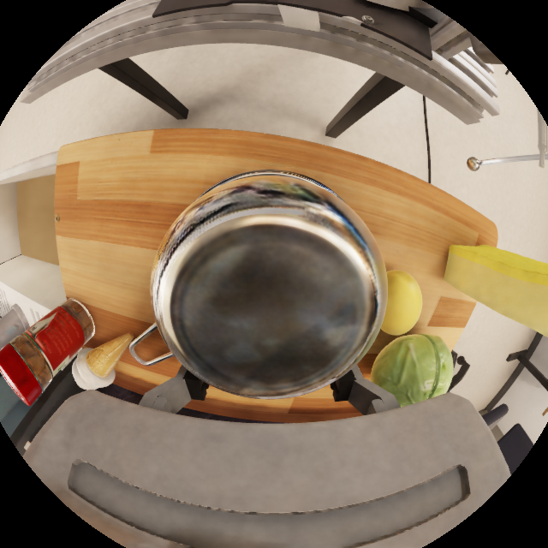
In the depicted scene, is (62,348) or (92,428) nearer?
(92,428)

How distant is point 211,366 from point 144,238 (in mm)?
90

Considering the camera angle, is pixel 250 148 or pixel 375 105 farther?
pixel 375 105

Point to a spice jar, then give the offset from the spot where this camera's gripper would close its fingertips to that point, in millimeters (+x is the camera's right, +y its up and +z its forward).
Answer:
[44,340], offset (-164, 13, -36)

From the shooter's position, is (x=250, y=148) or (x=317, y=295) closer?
(x=317, y=295)

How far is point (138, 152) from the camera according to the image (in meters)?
0.099

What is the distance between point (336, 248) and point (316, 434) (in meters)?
0.068

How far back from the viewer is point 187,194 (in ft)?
0.363

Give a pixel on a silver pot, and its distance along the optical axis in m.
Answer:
(256,275), 0.074 m

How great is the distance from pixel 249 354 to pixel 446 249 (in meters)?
0.153

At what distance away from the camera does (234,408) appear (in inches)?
6.98

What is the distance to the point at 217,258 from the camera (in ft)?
0.233

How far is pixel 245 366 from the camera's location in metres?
0.089

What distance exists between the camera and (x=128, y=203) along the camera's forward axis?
4.34 inches

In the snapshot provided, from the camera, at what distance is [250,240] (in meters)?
0.069

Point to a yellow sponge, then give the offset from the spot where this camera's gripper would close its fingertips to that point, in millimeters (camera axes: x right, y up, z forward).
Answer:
[501,277], offset (136, 59, -48)

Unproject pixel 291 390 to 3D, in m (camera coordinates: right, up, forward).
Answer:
(0.009, -0.057, 0.095)

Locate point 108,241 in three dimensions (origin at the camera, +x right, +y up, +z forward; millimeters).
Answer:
(-117, 23, 119)

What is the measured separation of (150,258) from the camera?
4.87 inches

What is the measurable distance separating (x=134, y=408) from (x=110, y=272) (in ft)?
0.338
